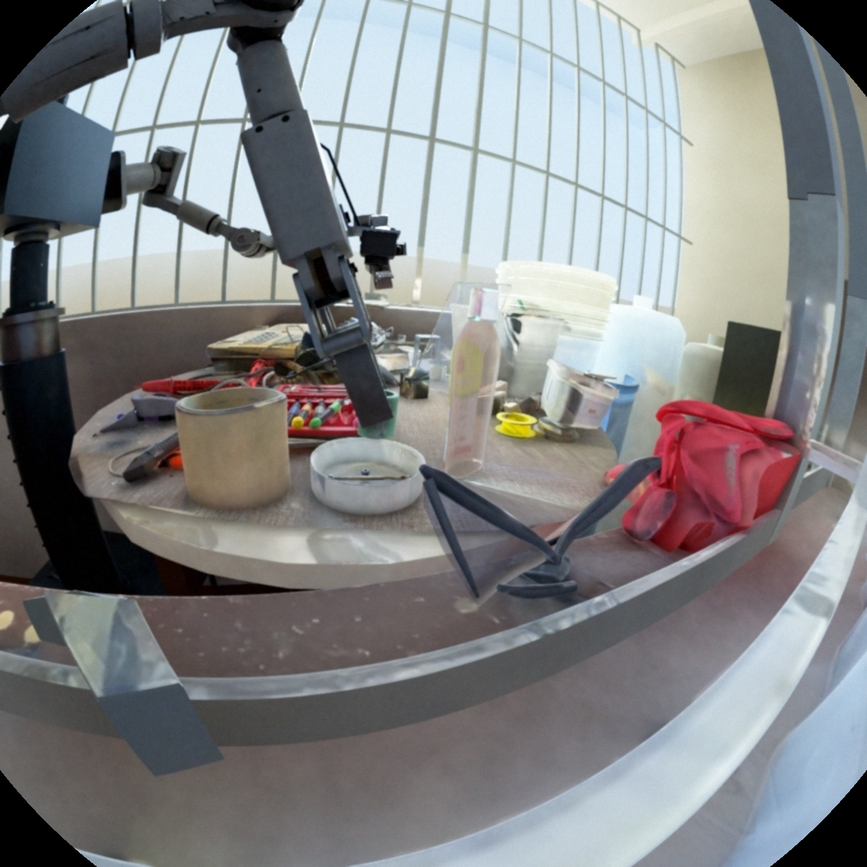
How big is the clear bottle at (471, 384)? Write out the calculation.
True span ≈ 13.9 cm
Opposite edges: (461, 477), (479, 320)
Span in pixels = √((479 - 461)² + (477 - 320)²) = 158 px
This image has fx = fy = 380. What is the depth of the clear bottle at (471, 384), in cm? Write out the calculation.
Distance from the camera = focal length · true span / span in pixels = 380 · 13.9 / 158 = 33.4 cm
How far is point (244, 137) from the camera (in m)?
0.156
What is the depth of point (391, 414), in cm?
25.6
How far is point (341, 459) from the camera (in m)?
0.339
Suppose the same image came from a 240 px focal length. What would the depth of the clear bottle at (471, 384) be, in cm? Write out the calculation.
Distance from the camera = focal length · true span / span in pixels = 240 · 13.9 / 158 = 21.1 cm
